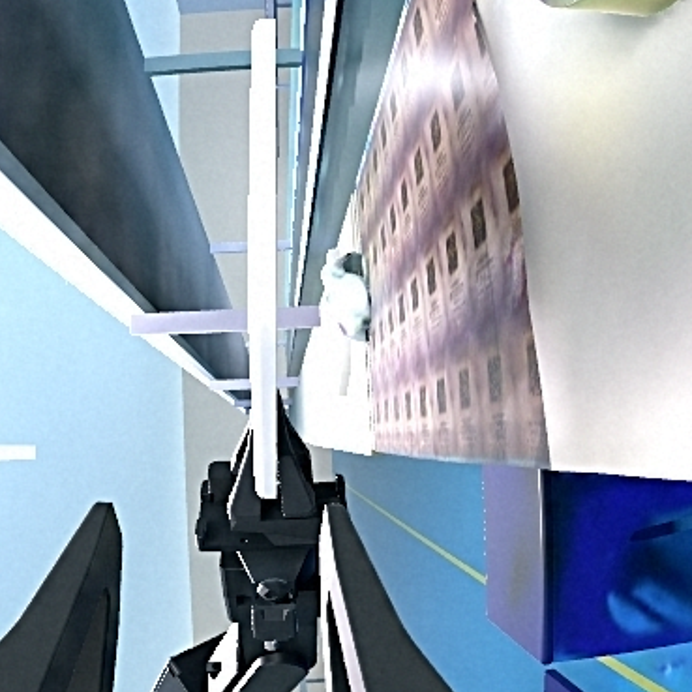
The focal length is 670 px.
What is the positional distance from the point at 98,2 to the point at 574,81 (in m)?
1.385

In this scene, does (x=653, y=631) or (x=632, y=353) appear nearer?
(x=632, y=353)

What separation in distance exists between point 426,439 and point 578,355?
1.019 ft

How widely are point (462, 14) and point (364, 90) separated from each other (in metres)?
0.523

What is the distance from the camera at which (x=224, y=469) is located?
461 millimetres

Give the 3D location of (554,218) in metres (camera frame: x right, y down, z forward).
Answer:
(0.093, -0.055, 0.285)

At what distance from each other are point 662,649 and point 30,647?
1789mm

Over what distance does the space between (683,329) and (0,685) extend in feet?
0.646

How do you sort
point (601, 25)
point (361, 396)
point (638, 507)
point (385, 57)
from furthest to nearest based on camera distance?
point (638, 507) → point (361, 396) → point (385, 57) → point (601, 25)

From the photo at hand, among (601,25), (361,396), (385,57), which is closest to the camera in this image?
(601,25)

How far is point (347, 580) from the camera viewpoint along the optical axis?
98mm

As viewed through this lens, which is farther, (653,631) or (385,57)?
(653,631)

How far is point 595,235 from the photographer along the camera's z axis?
248 mm

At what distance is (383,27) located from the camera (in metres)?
0.696

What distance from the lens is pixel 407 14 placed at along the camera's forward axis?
20.14 inches

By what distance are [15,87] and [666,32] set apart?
2.995 feet

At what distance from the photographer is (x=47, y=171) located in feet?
3.247

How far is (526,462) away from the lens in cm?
33.7

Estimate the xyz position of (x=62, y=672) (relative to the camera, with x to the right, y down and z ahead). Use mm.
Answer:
(-38, 46, 80)

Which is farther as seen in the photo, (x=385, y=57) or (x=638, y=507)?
(x=638, y=507)

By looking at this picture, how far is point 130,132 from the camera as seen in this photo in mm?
1654

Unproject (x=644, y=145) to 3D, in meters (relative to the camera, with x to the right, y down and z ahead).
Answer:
(0.101, -0.064, 0.203)

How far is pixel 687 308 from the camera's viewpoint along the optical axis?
0.189 meters
